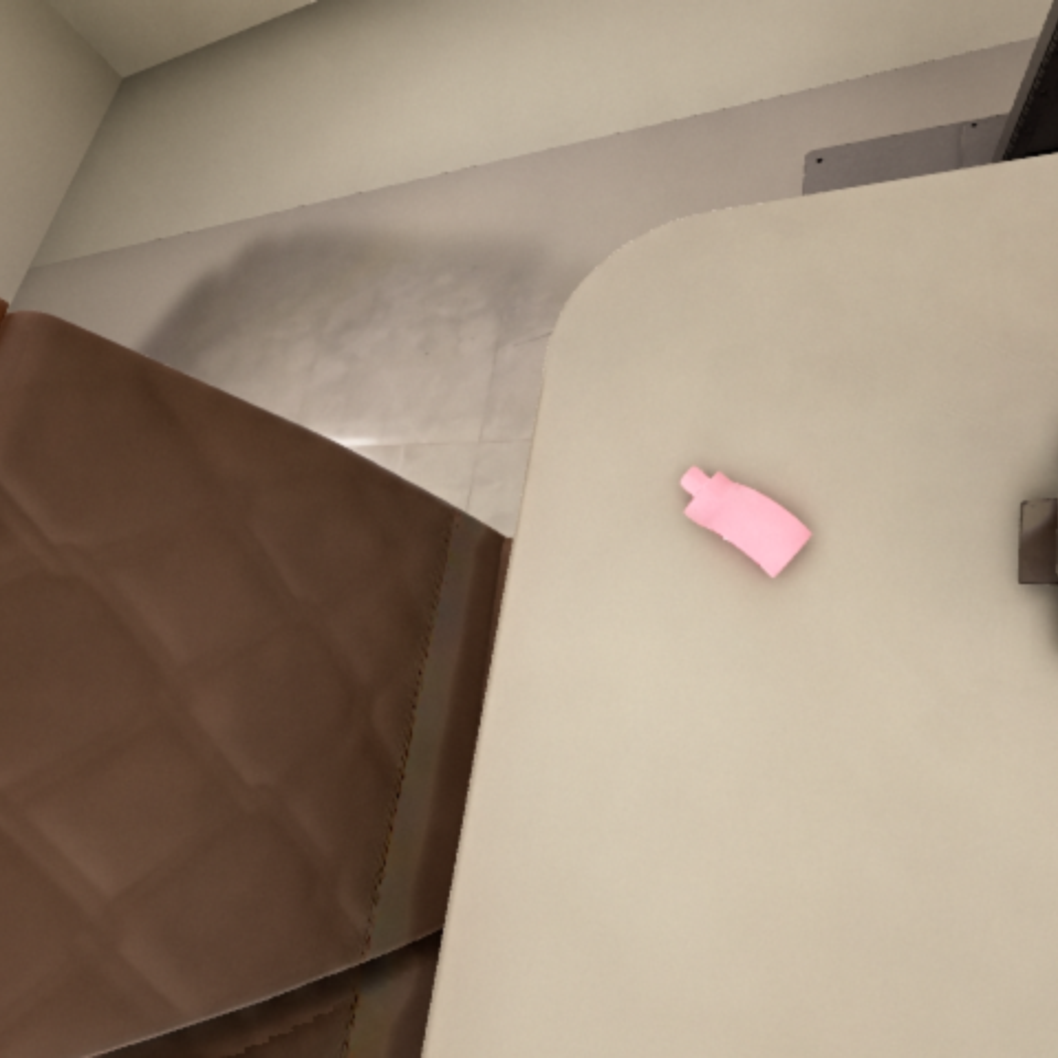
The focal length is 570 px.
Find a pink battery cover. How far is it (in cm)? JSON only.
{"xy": [772, 549], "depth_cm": 27.6}
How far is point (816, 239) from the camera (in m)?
0.336
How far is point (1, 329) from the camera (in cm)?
34.7
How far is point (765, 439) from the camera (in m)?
0.307
